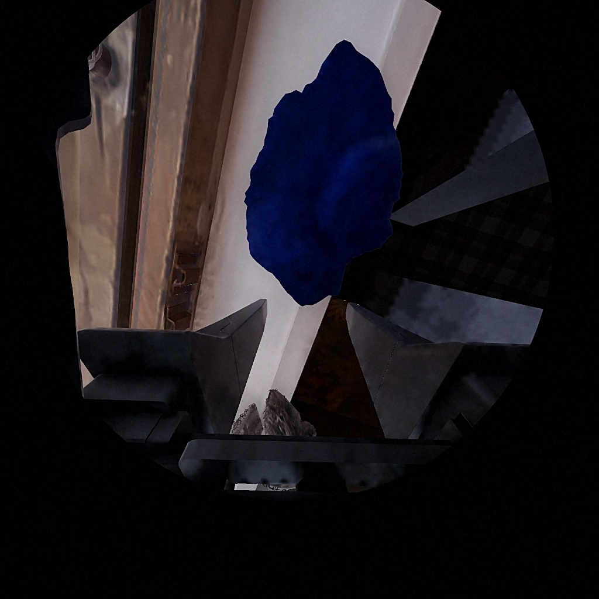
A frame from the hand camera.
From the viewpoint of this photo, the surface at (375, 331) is 8 centimetres away.
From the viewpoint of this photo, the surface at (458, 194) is 49 centimetres away.
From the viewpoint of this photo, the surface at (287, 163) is 10 centimetres away.
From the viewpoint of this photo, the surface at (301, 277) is 11 centimetres away.
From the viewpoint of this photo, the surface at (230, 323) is 8 centimetres away.
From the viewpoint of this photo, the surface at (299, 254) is 10 centimetres away.
